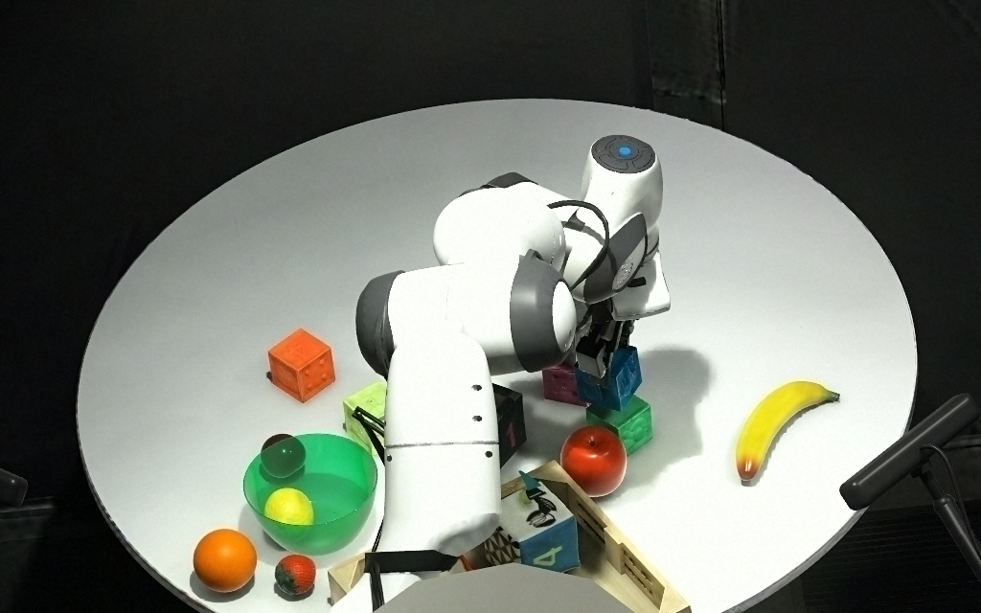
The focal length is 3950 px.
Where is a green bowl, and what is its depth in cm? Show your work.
Position in the image: (326, 463)
Edges: (269, 534), (359, 444)
Size in pixels = sqrt((359 - 269)**2 + (534 - 444)**2) = 127 px
Real size ~ 15.2 cm
Depth = focal length * real size / size in pixels = 3950 * 15.2 / 127 = 472.8 cm
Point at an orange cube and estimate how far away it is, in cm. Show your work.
Position in the image: (297, 364)
Edges: (283, 340), (320, 390)
Size in pixels = sqrt((320 - 283)**2 + (390 - 340)**2) = 62 px
Real size ~ 7.4 cm
Depth = focal length * real size / size in pixels = 3950 * 7.4 / 62 = 471.5 cm
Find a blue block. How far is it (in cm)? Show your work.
Position in the image: (620, 373)
Edges: (576, 387), (640, 375)
Size in pixels = sqrt((640 - 576)**2 + (387 - 375)**2) = 65 px
Real size ~ 7.6 cm
Depth = focal length * real size / size in pixels = 3950 * 7.6 / 65 = 461.8 cm
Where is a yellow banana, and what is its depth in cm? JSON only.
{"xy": [807, 392], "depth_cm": 458.7}
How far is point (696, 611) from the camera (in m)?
4.379
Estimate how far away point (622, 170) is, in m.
4.204
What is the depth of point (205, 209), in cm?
496.3
